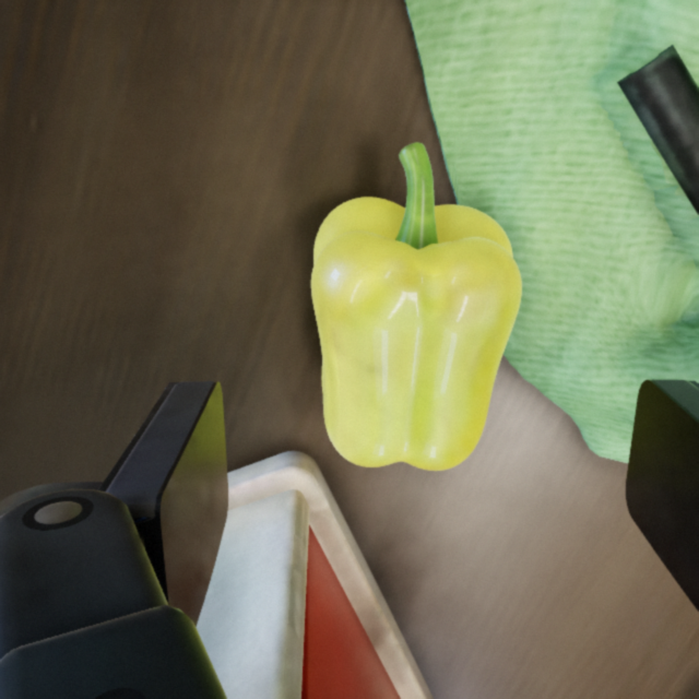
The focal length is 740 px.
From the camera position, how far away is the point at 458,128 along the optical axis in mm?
171

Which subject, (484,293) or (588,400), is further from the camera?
(588,400)

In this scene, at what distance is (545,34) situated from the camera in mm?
162

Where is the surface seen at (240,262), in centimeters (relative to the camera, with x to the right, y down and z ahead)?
(-2.7, -2.2, 18.6)

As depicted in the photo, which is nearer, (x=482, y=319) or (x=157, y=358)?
(x=482, y=319)

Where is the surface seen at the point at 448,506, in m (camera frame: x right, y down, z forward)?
(0.029, 0.045, 0.215)

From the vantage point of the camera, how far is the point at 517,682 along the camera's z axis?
0.795 ft

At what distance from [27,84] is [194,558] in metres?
0.130

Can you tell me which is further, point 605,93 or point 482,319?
point 605,93

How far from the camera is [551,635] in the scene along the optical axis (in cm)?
23.4

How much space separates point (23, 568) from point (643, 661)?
0.764ft

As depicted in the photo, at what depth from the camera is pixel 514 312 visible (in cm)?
15.1

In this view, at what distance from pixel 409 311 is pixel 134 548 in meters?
0.091

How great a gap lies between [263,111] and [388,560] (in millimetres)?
133

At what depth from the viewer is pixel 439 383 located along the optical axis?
154mm

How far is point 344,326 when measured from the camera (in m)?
0.147

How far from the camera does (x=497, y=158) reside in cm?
17.3
